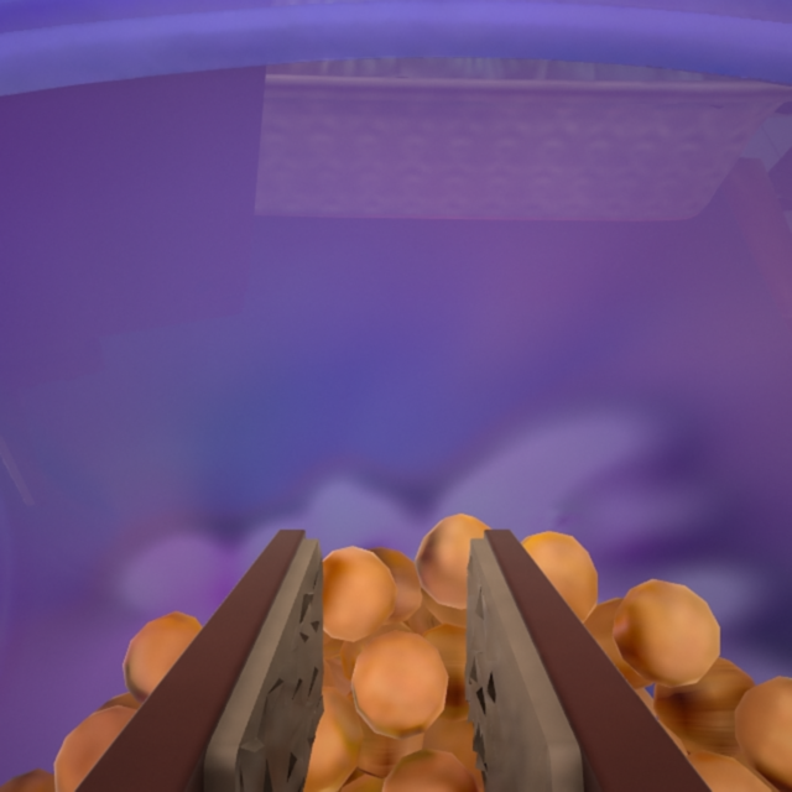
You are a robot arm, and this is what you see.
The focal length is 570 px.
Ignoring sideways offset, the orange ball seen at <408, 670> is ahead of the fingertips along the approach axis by 0.8 inches.
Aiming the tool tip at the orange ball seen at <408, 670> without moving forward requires 0.1 inches right and 0.8 inches down.
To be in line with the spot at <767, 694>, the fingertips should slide 2.4 inches right.
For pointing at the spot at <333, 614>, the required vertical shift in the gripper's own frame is down.
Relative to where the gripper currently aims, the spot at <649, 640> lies 1.7 inches right and 0.5 inches down.
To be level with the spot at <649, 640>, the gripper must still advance 0.7 inches.
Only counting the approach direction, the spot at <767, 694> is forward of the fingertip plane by 0.6 inches.
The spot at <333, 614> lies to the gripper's left.
